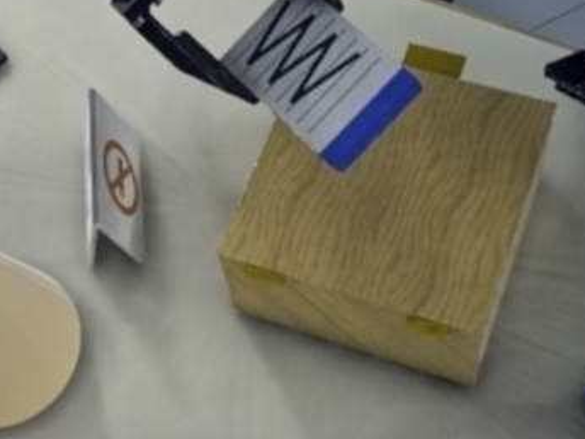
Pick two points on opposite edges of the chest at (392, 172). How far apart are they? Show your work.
Physical span ≈ 17.5 cm
Edges: (338, 341), (433, 49)
Span in pixels = √((433 − 338)² + (341 − 49)²) = 307 px
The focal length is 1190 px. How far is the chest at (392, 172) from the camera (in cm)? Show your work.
Distance from the camera = focal length × physical span ÷ span in pixels = 1190 × 17.5 ÷ 307 = 67.8 cm
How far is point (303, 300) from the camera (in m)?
0.65
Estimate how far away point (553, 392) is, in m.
0.66
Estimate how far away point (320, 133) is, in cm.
57.6
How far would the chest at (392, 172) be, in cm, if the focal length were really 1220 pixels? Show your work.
Distance from the camera = focal length × physical span ÷ span in pixels = 1220 × 17.5 ÷ 307 = 69.5 cm
